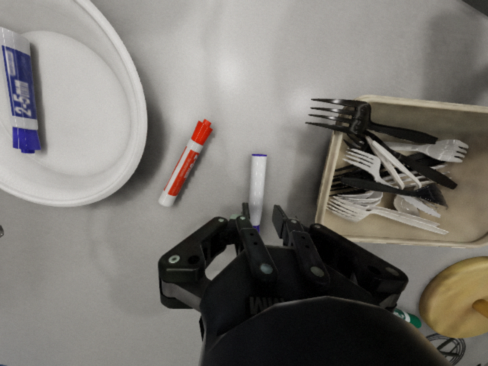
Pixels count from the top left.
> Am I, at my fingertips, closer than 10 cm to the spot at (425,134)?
No
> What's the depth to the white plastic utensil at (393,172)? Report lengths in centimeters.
17.7 cm
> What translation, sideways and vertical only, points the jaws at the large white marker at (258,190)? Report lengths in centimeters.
Left: 0.1 cm; up: 2.2 cm
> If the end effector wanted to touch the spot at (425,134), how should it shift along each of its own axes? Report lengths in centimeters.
Right: 19.5 cm; up: 8.9 cm; forward: 1.4 cm
